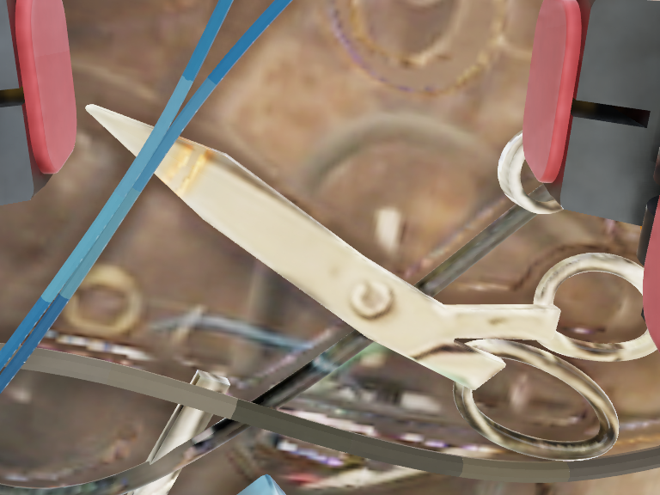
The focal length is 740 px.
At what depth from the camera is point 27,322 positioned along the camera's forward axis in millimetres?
205

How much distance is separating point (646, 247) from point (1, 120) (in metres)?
0.110

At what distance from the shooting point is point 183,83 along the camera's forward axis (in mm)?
196

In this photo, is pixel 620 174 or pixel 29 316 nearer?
pixel 620 174

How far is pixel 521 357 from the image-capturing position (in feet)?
0.788

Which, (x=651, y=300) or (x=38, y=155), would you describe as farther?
(x=38, y=155)

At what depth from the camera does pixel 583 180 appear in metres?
0.133

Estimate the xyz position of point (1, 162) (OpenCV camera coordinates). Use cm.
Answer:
(-5.8, -1.5, 12.9)

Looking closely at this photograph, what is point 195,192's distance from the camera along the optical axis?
0.683 feet

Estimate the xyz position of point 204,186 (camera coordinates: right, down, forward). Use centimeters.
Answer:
(-3.6, -1.7, 20.8)

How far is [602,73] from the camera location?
12.6cm

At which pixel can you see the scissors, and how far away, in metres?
(371,306), 0.222 metres

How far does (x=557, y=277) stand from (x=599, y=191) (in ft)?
0.345

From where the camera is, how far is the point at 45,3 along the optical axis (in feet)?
0.445

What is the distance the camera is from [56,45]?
0.143 meters

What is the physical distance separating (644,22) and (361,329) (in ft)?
0.419

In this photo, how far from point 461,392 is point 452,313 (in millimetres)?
28

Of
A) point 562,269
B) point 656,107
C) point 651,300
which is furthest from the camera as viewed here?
point 562,269
